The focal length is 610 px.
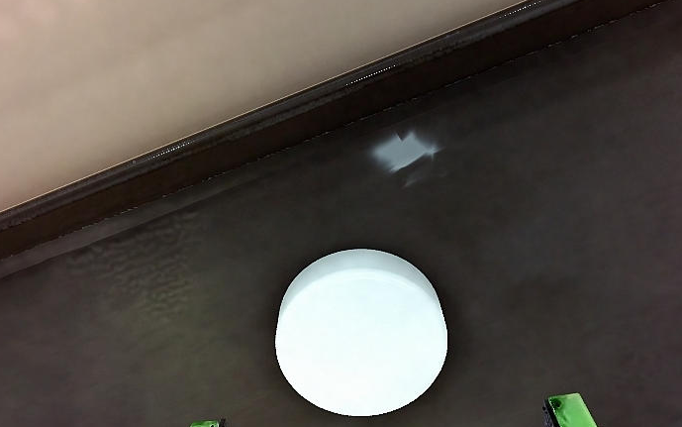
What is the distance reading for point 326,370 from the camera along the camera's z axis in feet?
0.621

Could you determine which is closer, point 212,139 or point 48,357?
point 212,139

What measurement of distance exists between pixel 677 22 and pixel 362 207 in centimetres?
10.2

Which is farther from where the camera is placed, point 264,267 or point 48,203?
point 264,267

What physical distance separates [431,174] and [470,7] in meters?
0.048

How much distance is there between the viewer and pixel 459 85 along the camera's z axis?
17.3 cm

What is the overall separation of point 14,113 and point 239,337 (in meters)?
0.097

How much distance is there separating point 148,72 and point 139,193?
35mm

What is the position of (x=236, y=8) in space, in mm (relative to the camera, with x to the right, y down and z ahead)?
(-29, -57, 171)

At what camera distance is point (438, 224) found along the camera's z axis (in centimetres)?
18.9

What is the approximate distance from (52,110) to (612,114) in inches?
6.43

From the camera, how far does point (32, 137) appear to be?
0.184 meters

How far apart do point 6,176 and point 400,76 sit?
0.125 metres

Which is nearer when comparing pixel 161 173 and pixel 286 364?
pixel 161 173

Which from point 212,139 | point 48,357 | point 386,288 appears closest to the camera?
point 212,139

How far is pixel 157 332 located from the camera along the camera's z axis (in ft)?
0.666

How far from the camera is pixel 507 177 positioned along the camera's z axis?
18.3cm

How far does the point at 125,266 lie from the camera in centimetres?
19.5

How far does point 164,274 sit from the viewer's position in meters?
0.196

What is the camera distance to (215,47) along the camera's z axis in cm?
17.5

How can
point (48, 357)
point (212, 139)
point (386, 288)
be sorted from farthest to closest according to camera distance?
point (48, 357), point (386, 288), point (212, 139)

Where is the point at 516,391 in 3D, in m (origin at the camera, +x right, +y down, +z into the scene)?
(0.061, 0.062, 0.211)

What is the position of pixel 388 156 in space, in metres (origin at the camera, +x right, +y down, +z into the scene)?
(0.014, -0.017, 0.182)
